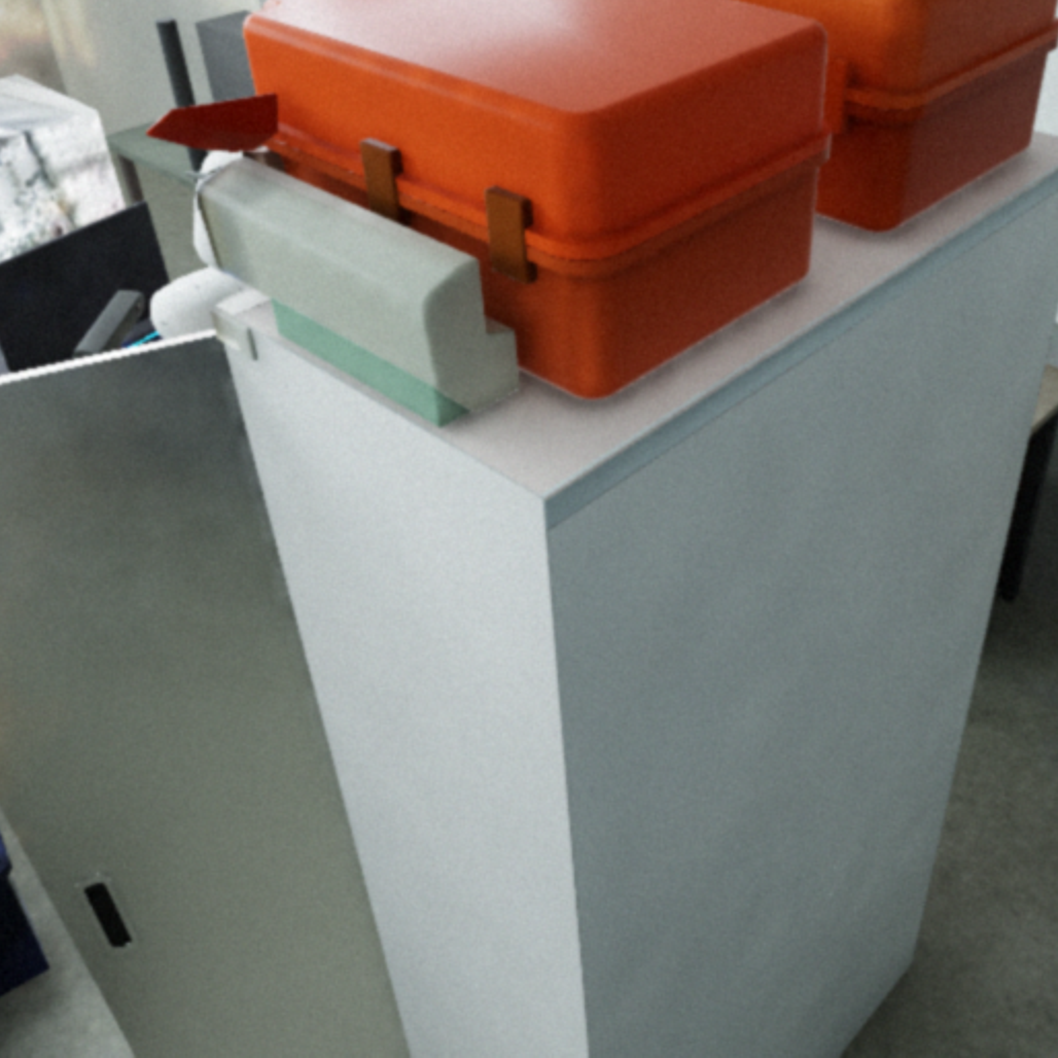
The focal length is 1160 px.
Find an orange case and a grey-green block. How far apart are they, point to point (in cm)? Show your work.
Orange case: pixel (651, 237), depth ≈ 90.1 cm
Grey-green block: pixel (328, 248), depth ≈ 94.1 cm
Gap in the image plane ≈ 26.1 cm
Depth gap = 94.1 - 90.1 = 4.0 cm
Straight-line distance = √(gap in the image plane² + depth gap²) = √(26.1² + 4.0²) = 26.4 cm
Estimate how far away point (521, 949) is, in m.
1.345
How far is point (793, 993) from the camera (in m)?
1.878
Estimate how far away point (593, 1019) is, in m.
1.320
